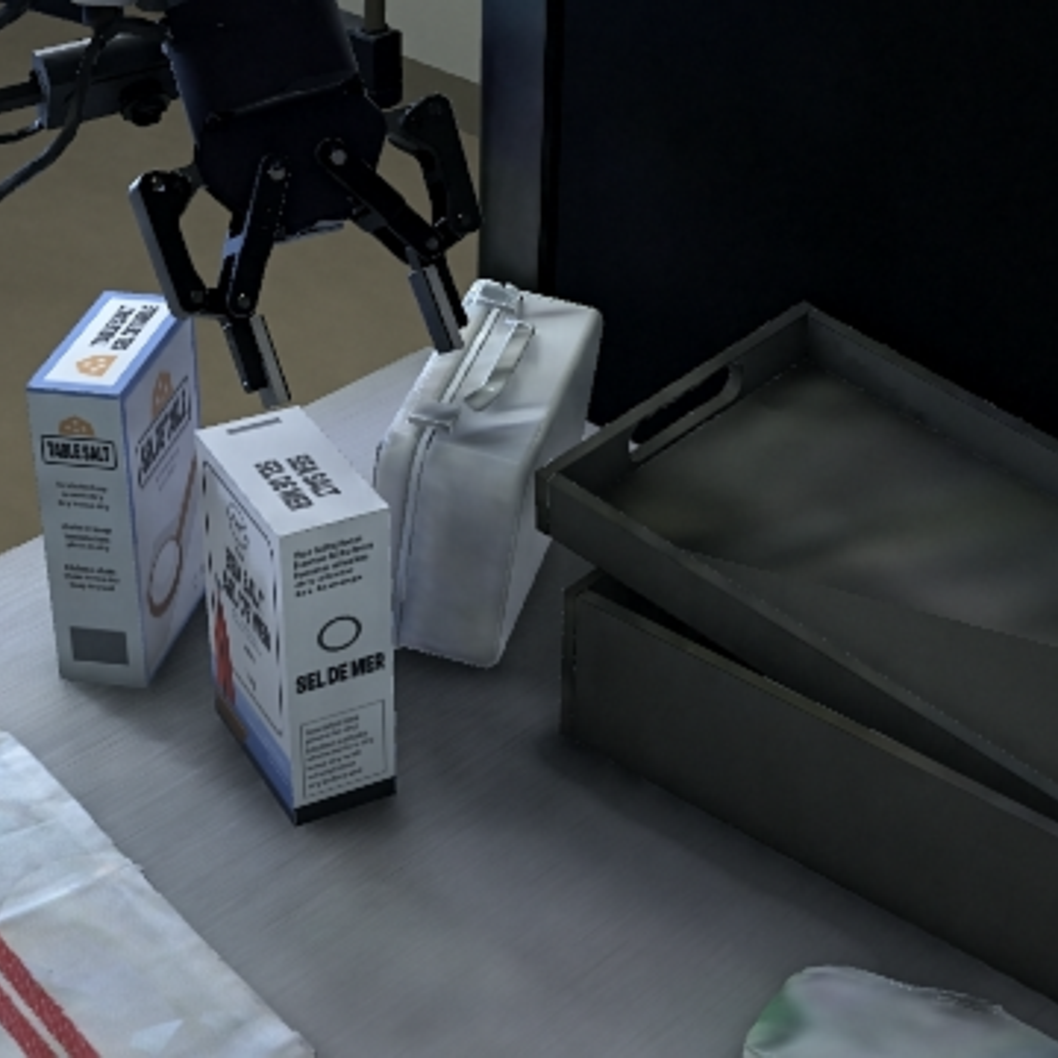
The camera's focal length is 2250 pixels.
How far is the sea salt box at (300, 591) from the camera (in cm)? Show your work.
Physical span ~ 18.8 cm
Edge pixels: (287, 409), (318, 819)
Span in the image = sqrt((318 - 287)**2 + (819 - 409)**2) = 411 px
Depth = focal length * physical span / span in the image = 2250 * 18.8 / 411 = 102.9 cm
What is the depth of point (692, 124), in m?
1.195
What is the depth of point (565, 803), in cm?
104.7
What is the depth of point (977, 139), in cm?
107.3
